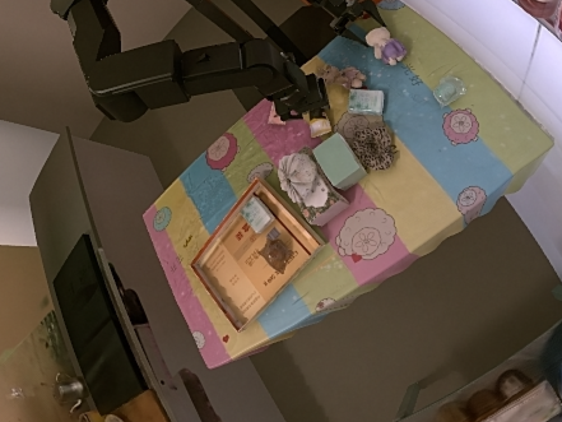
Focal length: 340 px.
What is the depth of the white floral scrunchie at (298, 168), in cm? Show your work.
True span: about 10.2 cm
Opposite edges: (297, 153), (297, 201)
Span in the image = 201 - 153 = 48 px
Distance = focal length * true span / span in the image = 340 * 10.2 / 48 = 72.2 cm
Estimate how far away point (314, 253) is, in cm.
73.4
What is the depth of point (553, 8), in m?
0.27
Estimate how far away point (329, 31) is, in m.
1.34
